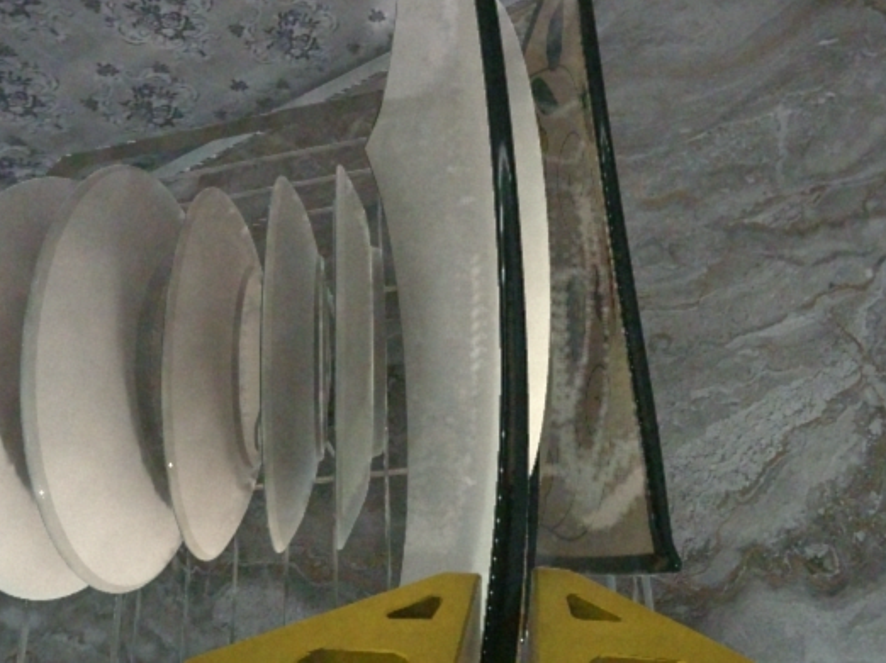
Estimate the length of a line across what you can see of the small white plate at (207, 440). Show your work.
Real span ≈ 17.0 cm
Edge pixels: (209, 559), (212, 186)
Span in the image = √((212 - 209)² + (559 - 186)²) = 373 px
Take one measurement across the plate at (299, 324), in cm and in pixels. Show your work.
Real span ≈ 15.7 cm
Edge pixels: (292, 186), (292, 537)
Span in the image = 537 - 186 = 351 px
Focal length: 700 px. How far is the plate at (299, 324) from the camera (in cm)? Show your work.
Depth = focal length × real span / span in the image = 700 × 15.7 / 351 = 31.3 cm
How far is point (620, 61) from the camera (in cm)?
47.7
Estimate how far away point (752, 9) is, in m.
0.47
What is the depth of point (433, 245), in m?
0.26
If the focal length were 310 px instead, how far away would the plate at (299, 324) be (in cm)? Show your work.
Depth = focal length × real span / span in the image = 310 × 15.7 / 351 = 13.9 cm
